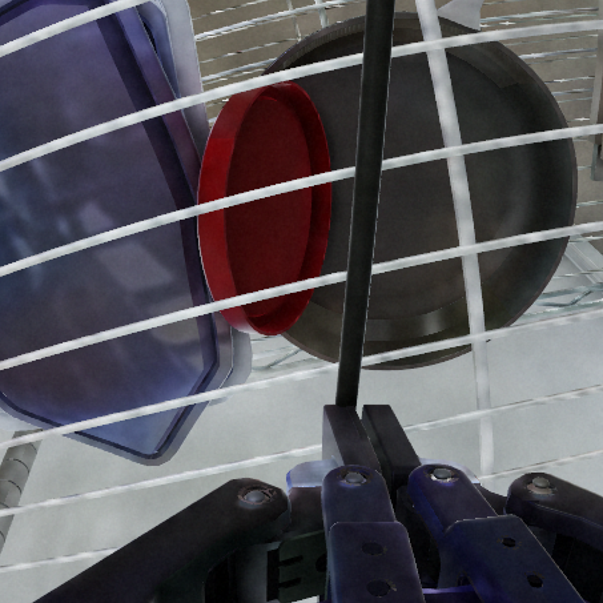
Between the spot at pixel <293, 268> and the spot at pixel <36, 377>, how far is it?
1) 50.4 cm
2) 18.4 cm
3) 30.4 cm
2
Give the depth of the spot at pixel <0, 586> relative to the camera.
1) 55.5 cm
2) 25.5 cm
1
For the log: distance between the spot at pixel <0, 586> and the spot at pixel <272, 445>?
1) 32.5 cm
2) 54.2 cm
1
If I'm looking through this camera, how far away is the spot at pixel <388, 586>?
1) 1.9 cm
2) 8.4 cm
3) 3.9 cm
4) 0.9 cm
2
